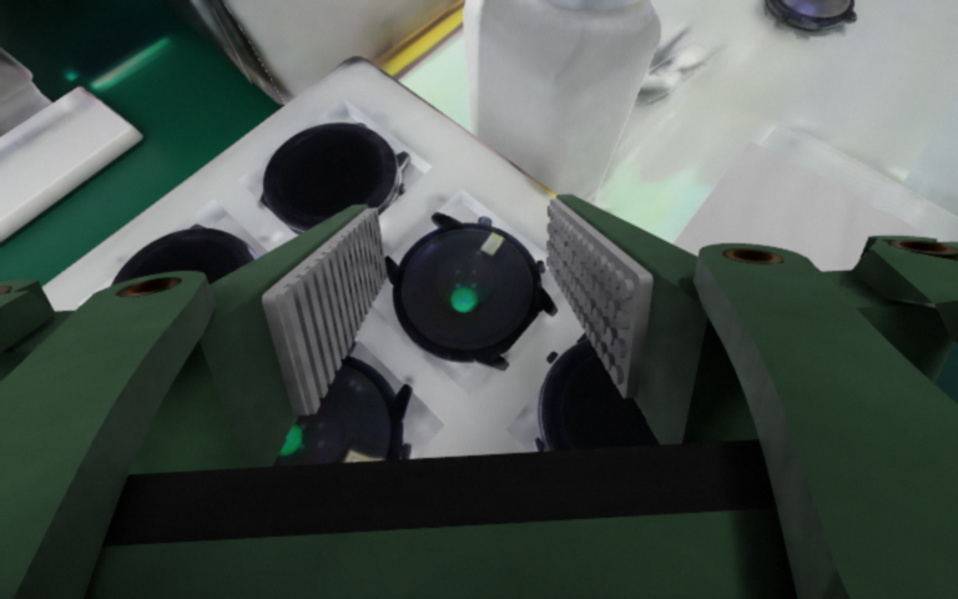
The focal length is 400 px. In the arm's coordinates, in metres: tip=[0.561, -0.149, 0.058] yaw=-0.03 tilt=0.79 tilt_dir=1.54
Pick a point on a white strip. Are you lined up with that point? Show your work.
White strip: pixel (76, 146)
Going straight down, the gripper lands at: (466, 256)
Gap right in the picture ≈ -0.207 m
Gap up in the picture ≈ 0.103 m
Picture right, in the arm's axes = (cos(yaw), sin(yaw)) = (cos(-0.03), sin(-0.03)) = (1.000, -0.030)
Picture up, in the arm's axes = (-sin(yaw), cos(yaw)) = (0.030, 1.000)
Move = gap right * picture right + gap up * picture up = -0.207 * (1.000, -0.030) + 0.103 * (0.030, 1.000) = (-0.204, 0.109) m
Target = tip + move = (0.561, -0.149) + (-0.204, 0.109) = (0.357, -0.040) m
Length of the move = sqrt((-0.204)^2 + 0.109^2) = 0.231 m
Lined up (within 0.02 m)? 0.231 >= 0.02, so no
